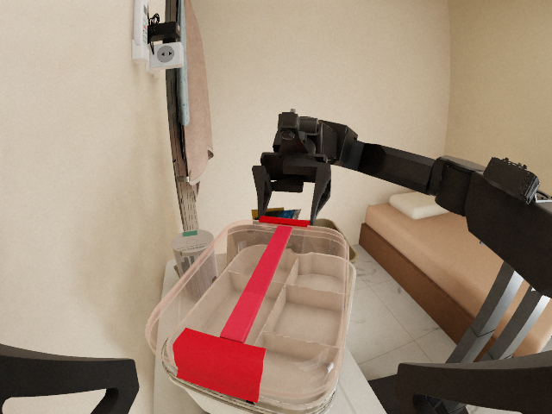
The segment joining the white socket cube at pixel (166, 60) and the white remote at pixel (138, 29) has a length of 0.14 m.
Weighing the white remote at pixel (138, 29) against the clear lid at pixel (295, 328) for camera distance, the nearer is the clear lid.
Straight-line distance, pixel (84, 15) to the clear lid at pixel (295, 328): 0.38 m.
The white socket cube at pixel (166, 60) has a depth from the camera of 0.49 m.
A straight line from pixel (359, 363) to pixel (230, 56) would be 2.14 m long.
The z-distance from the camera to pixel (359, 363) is 1.29 m.
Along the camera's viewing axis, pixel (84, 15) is 0.17 m out.
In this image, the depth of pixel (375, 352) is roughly 1.35 m.
